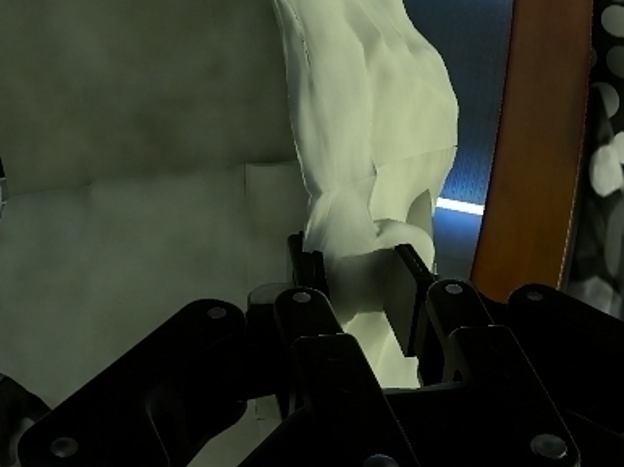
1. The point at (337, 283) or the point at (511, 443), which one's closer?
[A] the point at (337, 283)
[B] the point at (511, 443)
[B] the point at (511, 443)
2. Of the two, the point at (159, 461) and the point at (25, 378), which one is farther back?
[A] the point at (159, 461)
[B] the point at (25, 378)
[B] the point at (25, 378)
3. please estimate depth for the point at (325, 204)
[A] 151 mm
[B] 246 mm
[A] 151 mm
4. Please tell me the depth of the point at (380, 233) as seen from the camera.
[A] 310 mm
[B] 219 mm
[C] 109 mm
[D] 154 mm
[D] 154 mm
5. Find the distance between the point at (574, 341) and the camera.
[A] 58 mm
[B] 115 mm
[B] 115 mm
